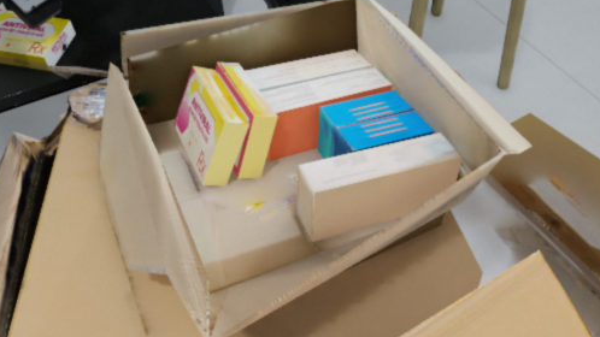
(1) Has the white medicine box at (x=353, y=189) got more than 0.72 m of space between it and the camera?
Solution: No.
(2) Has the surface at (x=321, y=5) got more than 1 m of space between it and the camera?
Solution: No.
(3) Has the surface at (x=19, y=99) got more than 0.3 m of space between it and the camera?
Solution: Yes.
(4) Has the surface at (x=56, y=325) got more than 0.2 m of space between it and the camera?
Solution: Yes.
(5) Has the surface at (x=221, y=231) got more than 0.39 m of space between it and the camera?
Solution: Yes.
